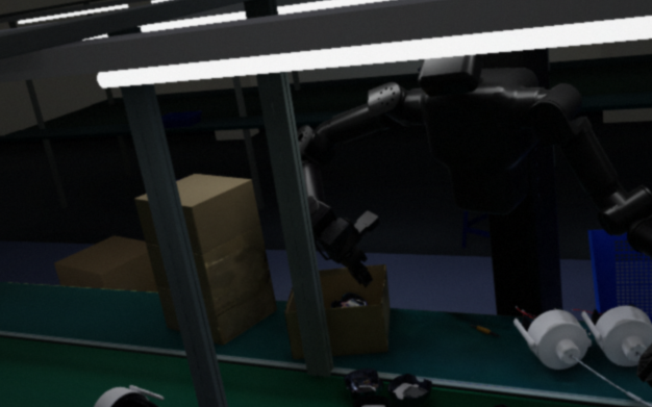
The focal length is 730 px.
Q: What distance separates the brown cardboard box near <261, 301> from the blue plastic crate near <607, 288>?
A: Measured point to point, the brown cardboard box near <261, 301> and the blue plastic crate near <607, 288> are 1.53 m apart.
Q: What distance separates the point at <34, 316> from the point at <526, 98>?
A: Measured point to point, the point at <34, 316> and the point at <526, 98> are 1.96 m apart.
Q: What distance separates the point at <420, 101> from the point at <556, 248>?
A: Measured point to point, the point at <420, 101> and the point at <556, 248> are 0.68 m apart.
